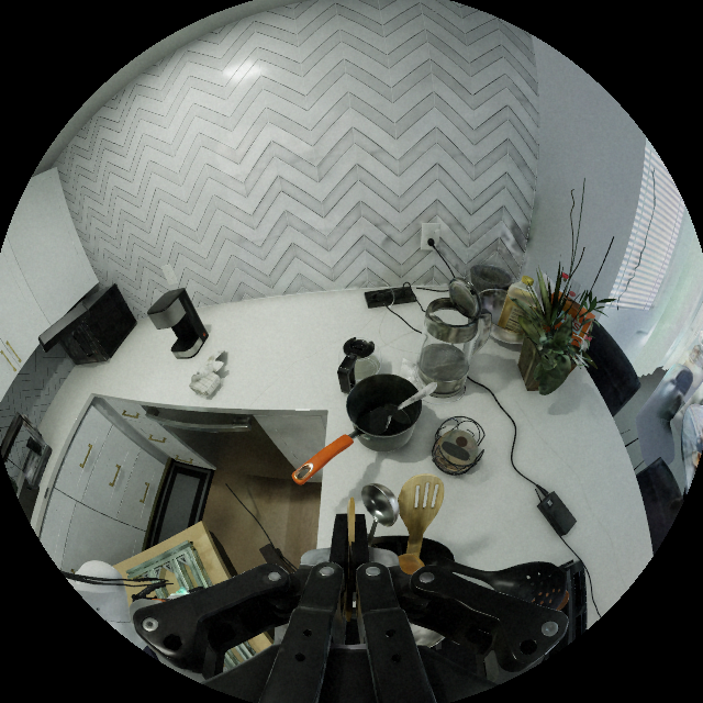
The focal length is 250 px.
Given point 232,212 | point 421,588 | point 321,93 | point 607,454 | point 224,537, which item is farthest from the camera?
point 224,537

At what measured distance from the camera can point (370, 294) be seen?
1027 mm

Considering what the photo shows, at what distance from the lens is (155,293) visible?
113.8 centimetres

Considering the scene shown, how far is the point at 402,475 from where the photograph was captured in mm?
522

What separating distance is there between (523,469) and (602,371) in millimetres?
739

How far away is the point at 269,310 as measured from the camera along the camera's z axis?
42.61 inches

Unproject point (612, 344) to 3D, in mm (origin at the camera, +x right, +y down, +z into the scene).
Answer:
(1103, -30, 651)

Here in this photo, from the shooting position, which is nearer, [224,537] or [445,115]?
[445,115]

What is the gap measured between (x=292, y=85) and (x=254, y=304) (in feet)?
3.240

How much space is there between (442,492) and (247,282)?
116.0 centimetres

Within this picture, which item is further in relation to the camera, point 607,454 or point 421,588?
point 607,454

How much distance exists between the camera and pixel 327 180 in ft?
2.592

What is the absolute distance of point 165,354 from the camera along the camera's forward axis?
37.40 inches

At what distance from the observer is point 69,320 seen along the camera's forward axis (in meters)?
0.344

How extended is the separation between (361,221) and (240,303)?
714 mm

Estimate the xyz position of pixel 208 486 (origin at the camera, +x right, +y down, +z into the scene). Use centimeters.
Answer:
(-97.4, 91.4, 134.5)

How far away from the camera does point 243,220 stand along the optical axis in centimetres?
89.4

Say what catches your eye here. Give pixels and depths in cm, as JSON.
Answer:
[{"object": "green potted plant", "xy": [537, 371], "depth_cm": 52.3}, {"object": "electric kettle", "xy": [452, 313], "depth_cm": 63.2}, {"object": "coffee maker", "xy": [181, 323], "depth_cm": 93.3}, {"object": "wooden utensil", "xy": [350, 504], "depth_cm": 9.8}, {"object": "wooden turner", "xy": [421, 520], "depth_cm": 28.6}, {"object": "saucepan", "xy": [360, 398], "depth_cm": 62.2}]
